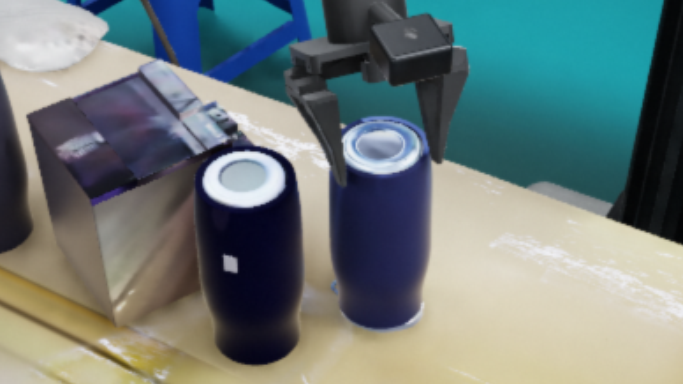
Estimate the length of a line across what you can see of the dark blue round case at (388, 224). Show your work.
Actual size ≈ 7.7 cm
Endpoints: (329, 224), (430, 224)
Size in pixels = 430 - 329 = 101 px
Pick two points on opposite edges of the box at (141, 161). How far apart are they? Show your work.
Actual size ≈ 18.9 cm
Endpoints: (108, 83), (196, 290)
Size in pixels = sqrt((196 - 108)^2 + (290 - 83)^2) = 225 px
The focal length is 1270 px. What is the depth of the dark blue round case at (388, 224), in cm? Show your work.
Distance from the camera = focal length * actual size / size in pixels = 1270 * 7.7 / 101 = 96.8 cm
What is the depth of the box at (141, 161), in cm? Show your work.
Distance from the camera = focal length * actual size / size in pixels = 1270 * 18.9 / 225 = 106.7 cm
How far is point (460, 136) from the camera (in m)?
2.32
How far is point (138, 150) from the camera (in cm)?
100.3
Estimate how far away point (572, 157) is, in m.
2.26
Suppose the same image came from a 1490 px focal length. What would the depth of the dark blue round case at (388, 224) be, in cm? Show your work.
Distance from the camera = focal length * actual size / size in pixels = 1490 * 7.7 / 101 = 113.6 cm
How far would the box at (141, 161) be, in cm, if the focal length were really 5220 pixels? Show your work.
Distance from the camera = focal length * actual size / size in pixels = 5220 * 18.9 / 225 = 438.5 cm
